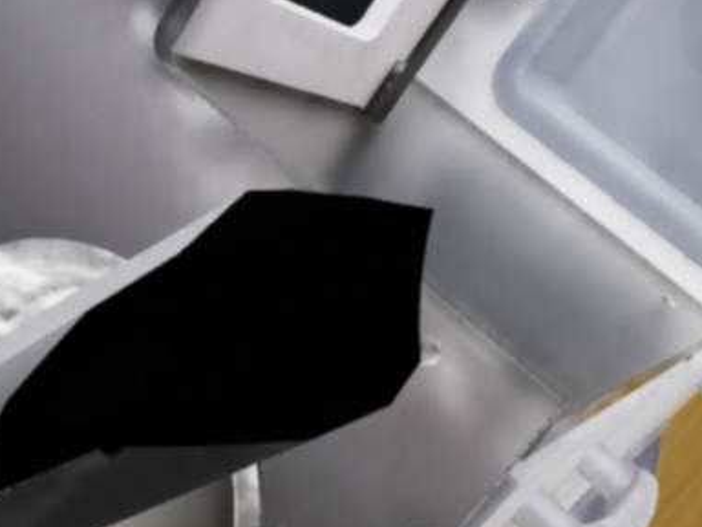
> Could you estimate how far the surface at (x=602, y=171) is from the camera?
23.1 in
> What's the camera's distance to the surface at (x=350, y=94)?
15.7 in
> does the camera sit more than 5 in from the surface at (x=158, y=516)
yes
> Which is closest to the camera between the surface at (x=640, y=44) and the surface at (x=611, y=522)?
the surface at (x=611, y=522)
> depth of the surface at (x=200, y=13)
11.6 in
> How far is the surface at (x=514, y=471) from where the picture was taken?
9.6 in
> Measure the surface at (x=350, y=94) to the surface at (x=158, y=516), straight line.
7.5 in
